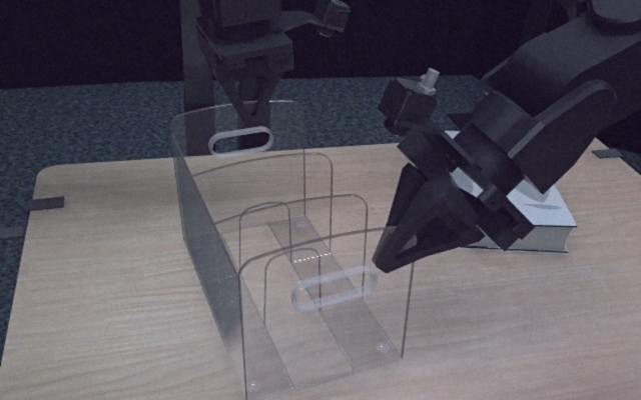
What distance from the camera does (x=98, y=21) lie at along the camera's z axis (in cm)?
228.3

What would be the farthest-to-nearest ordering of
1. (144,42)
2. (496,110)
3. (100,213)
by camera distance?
1. (144,42)
2. (100,213)
3. (496,110)

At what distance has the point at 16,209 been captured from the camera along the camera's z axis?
1749 millimetres

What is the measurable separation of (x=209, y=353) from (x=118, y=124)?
1.754 m

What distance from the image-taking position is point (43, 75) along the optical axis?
91.61 inches

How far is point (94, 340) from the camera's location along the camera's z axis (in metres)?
0.574

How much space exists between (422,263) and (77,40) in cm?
198.4

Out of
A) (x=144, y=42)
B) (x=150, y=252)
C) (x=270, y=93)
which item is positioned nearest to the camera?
(x=270, y=93)

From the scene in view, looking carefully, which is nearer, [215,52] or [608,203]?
[215,52]

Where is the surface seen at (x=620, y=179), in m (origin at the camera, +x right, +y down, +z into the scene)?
(0.416, -0.028, 0.877)

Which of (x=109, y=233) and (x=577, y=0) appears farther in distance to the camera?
(x=109, y=233)

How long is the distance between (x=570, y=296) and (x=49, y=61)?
7.047 feet

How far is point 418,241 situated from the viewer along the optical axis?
1.589ft

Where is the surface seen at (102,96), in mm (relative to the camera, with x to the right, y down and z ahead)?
(-803, -382, 2333)

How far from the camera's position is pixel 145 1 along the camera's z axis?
226.9cm

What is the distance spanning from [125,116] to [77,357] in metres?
1.785

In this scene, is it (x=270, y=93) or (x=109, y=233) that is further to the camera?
(x=109, y=233)

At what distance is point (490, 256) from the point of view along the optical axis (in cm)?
71.6

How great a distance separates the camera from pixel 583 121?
421 mm

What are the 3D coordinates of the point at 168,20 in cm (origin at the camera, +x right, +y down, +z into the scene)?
(-55.9, -66.2, 233.2)

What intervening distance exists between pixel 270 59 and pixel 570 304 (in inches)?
15.63

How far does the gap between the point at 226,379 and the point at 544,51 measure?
1.208 feet

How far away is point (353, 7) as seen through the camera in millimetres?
2459
